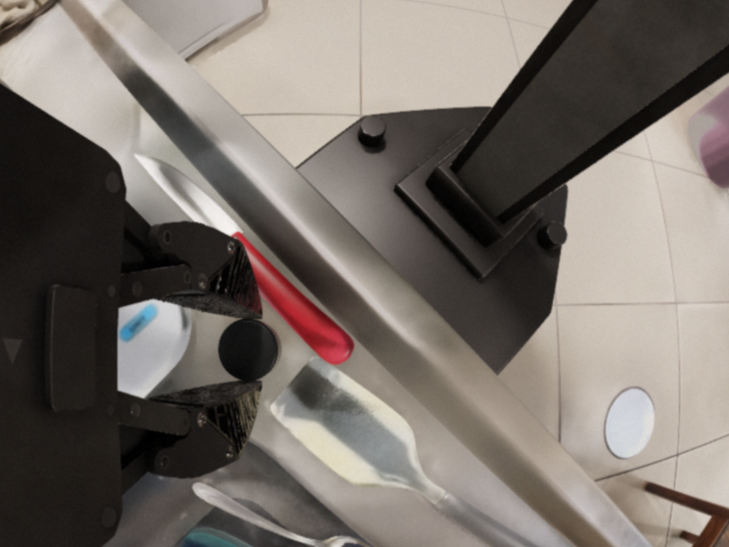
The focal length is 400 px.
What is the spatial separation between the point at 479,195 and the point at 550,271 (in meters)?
0.267

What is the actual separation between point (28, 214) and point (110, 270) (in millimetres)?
23

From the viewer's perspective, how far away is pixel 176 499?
11.44 inches

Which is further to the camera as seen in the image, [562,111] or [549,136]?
[549,136]

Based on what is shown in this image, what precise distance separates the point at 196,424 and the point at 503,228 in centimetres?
65.6

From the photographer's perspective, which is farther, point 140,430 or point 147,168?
point 147,168

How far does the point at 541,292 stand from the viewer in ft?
2.590

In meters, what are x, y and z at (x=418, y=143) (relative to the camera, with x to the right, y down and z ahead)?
(0.111, -0.276, 0.819)

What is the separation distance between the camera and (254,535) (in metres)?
0.298

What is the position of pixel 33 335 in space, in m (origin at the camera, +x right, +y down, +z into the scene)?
(-0.054, 0.009, 0.050)

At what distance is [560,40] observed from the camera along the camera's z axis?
1.101 feet

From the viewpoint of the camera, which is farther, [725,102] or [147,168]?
[725,102]

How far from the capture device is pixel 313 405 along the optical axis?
0.680 ft

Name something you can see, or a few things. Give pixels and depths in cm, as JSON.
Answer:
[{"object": "red handled knife", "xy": [171, 178], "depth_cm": 22.0}, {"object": "metal spatula", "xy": [381, 453], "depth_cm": 20.6}, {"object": "black bottle cap", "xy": [239, 341], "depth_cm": 18.6}]

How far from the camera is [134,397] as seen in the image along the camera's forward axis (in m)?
0.090

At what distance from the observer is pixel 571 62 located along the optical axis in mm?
342

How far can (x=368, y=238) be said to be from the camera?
77.0cm

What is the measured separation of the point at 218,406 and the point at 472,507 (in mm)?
159
